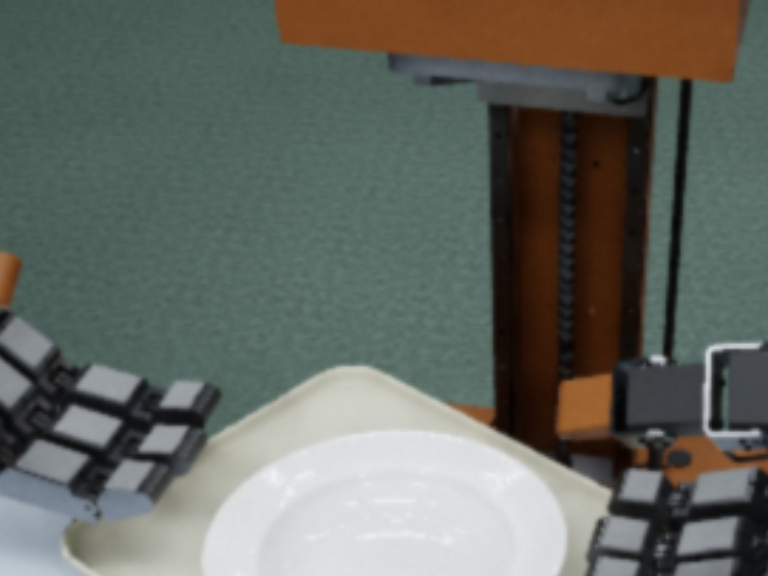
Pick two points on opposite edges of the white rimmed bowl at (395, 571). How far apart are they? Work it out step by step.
Real span ≈ 21.1 cm
Opposite edges: (204, 550), (566, 550)
Span in pixels = 566 - 204 = 362 px
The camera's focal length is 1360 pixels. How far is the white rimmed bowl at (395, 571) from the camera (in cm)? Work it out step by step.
Distance from the camera = focal length * real span / span in pixels = 1360 * 21.1 / 362 = 79.3 cm
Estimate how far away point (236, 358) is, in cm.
218.5
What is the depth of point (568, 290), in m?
1.249
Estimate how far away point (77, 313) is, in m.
2.284
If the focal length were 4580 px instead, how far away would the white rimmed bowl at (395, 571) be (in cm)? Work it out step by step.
Distance from the camera = focal length * real span / span in pixels = 4580 * 21.1 / 362 = 267.0 cm
